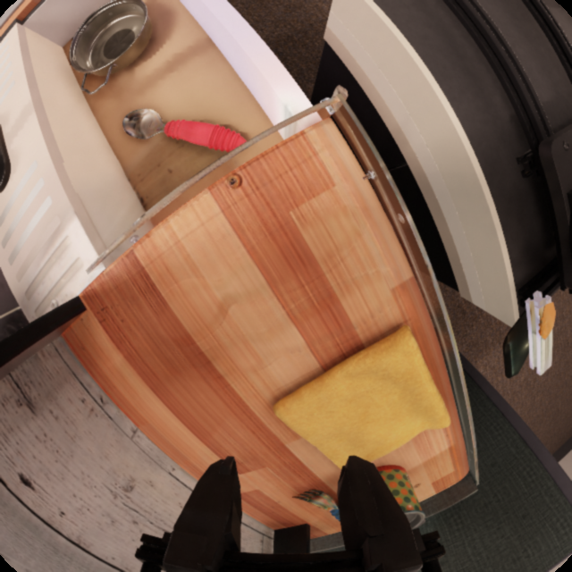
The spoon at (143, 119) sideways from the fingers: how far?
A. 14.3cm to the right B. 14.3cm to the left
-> B
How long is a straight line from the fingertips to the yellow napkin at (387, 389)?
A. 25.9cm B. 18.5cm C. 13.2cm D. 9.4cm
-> D
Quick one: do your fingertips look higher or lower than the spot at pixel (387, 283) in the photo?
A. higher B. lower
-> B
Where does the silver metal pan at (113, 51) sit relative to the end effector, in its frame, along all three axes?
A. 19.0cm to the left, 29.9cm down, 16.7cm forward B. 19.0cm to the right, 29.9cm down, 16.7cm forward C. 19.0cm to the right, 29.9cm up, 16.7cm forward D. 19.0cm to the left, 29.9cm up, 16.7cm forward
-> D
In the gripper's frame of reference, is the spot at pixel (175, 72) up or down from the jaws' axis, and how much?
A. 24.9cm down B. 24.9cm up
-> B
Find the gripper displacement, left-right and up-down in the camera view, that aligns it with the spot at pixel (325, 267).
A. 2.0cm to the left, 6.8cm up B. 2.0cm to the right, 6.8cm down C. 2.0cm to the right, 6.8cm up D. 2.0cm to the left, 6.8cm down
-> C
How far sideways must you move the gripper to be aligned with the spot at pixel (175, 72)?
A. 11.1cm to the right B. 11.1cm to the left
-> B
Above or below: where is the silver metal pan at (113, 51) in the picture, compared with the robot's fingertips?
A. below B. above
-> B
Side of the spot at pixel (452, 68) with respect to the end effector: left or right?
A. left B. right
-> B
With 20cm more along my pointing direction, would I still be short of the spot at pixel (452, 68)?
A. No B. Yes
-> A
